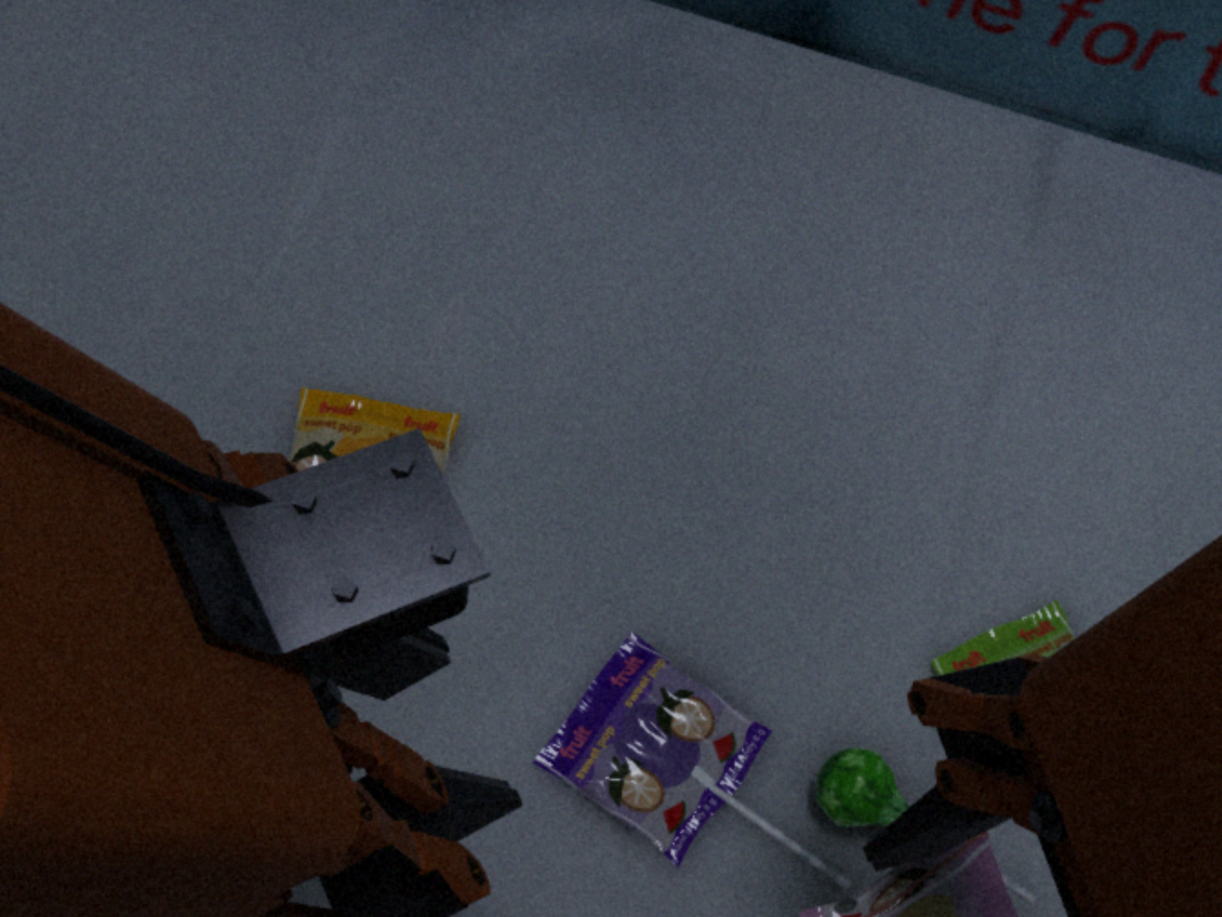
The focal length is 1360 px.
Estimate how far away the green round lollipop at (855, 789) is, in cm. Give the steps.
True span ≈ 2.6 cm
Endpoints: (837, 751), (873, 824)
Apparent span = √((873 − 837)² + (824 − 751)²) = 81 px
Depth = focal length × true span ÷ apparent span = 1360 × 2.6 ÷ 81 = 43.7 cm
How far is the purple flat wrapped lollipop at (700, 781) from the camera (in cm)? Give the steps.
True span ≈ 10.9 cm
Endpoints: (583, 697), (847, 887)
Apparent span = √((847 − 583)² + (887 − 697)²) = 325 px
Depth = focal length × true span ÷ apparent span = 1360 × 10.9 ÷ 325 = 45.6 cm
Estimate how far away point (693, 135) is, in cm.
54.5
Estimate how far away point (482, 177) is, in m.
0.532
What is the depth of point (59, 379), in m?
0.184
